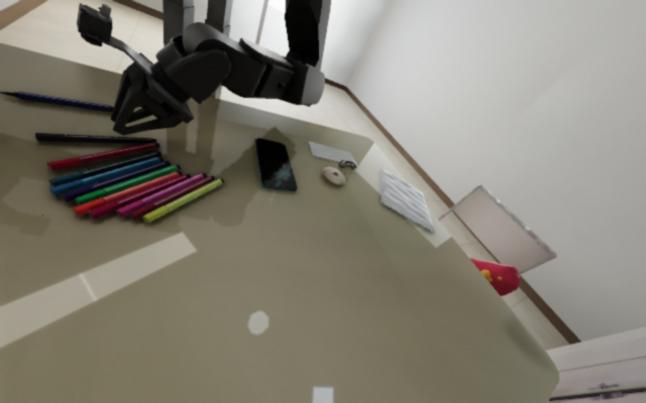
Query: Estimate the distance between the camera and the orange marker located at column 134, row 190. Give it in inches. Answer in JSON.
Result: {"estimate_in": 11.7}
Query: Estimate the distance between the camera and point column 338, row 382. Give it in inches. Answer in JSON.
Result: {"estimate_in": 10.1}
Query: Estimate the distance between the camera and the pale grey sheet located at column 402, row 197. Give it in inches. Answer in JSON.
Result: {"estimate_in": 24.2}
